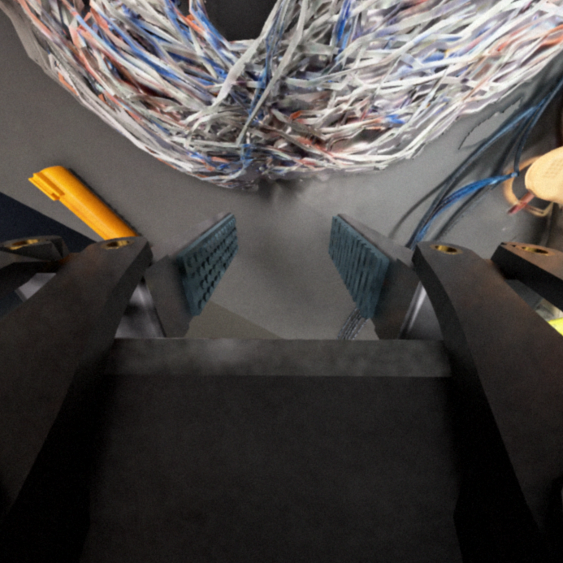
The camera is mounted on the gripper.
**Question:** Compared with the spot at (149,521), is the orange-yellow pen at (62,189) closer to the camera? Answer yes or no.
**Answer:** no

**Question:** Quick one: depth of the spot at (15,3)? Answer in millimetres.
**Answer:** ~91 millimetres

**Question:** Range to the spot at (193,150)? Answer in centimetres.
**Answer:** ~11.7 centimetres

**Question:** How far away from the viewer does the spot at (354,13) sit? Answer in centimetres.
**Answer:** ~6.8 centimetres

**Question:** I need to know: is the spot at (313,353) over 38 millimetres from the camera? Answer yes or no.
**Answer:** no

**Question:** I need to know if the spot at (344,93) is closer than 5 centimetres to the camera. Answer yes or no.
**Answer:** no

